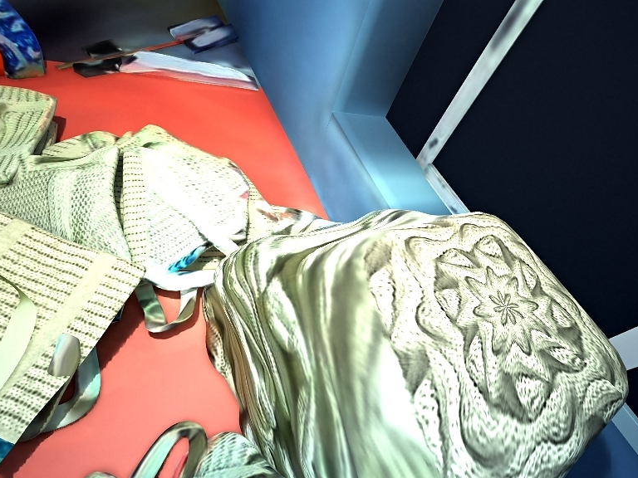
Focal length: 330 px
Of pixel column 493, row 275 and the draped knitted fabric near column 264, row 289, the one in front from the camera's view is pixel column 493, row 275.
The distance separating the draped knitted fabric near column 264, row 289 and pixel column 503, row 299 is roughly 36.4 cm.
Pixel column 142, row 427 lies at roughly 62.6 cm from the camera.
In this image, the depth of pixel column 503, row 299 is roughly 37.5 cm.
The distance from the camera to pixel column 101, row 82 is 120.8 cm.
When pixel column 309, row 353 and pixel column 351, row 353 are compared by camera distance, the farther is pixel column 309, row 353.
Seen from the camera, pixel column 140, row 470 lies at a depth of 58.1 cm.
